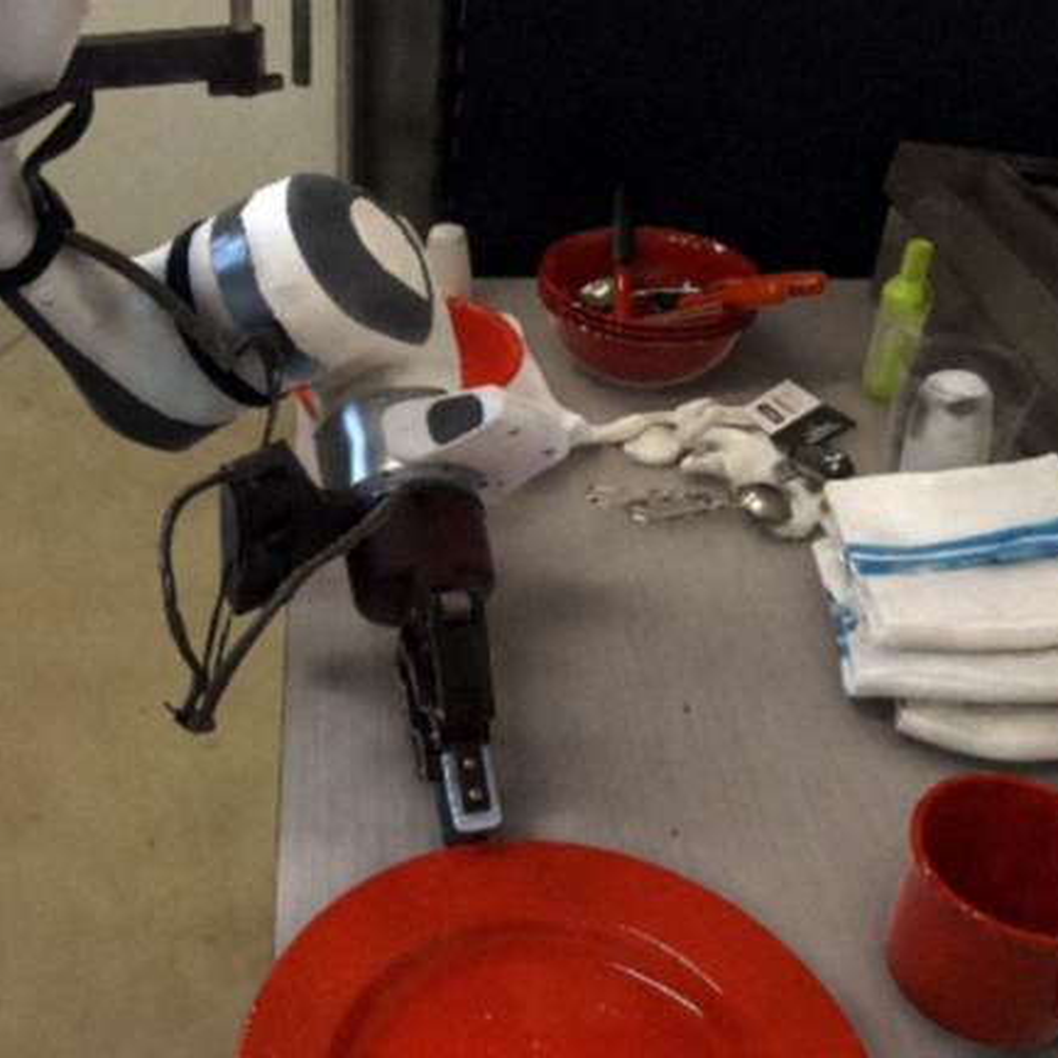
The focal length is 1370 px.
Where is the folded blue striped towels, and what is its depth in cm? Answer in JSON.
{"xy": [1032, 549], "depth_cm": 76.5}
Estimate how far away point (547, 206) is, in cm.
116.1
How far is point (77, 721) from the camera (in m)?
2.035
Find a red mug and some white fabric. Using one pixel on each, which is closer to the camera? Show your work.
Red mug: pixel (963, 929), depth: about 55.0 cm
White fabric: pixel (723, 459), depth: about 91.3 cm
Depths: 55.0 < 91.3
Closer: red mug
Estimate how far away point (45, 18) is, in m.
0.514
